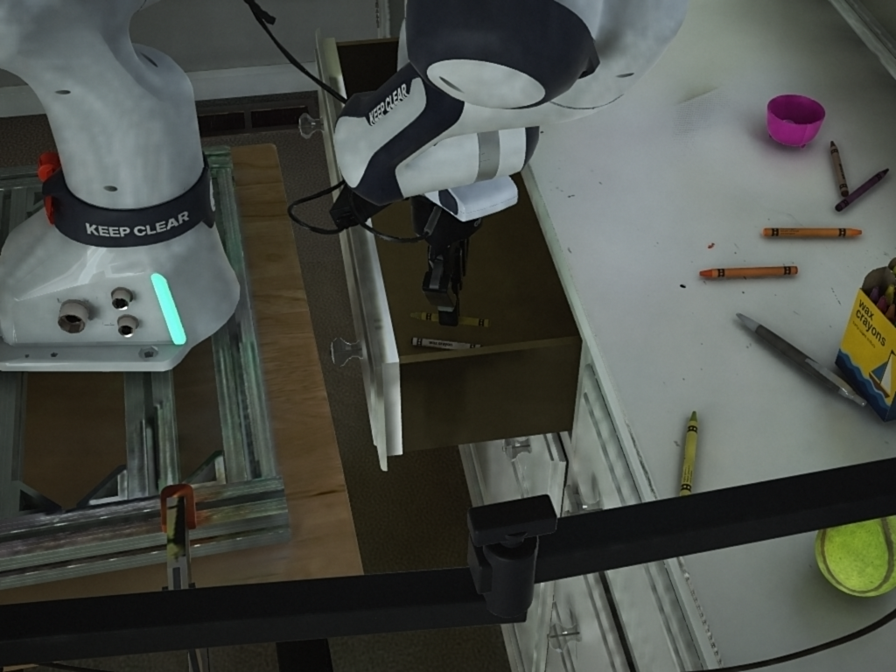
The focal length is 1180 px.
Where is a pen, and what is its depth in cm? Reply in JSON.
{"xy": [766, 334], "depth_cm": 100.8}
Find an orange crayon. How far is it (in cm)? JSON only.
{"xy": [773, 233], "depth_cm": 111.6}
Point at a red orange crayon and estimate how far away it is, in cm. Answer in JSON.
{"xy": [714, 273], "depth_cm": 107.1}
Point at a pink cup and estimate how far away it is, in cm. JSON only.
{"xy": [780, 108], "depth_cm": 124.6}
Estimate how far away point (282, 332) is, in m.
1.10
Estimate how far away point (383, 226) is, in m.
1.51
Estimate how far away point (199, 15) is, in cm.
275.7
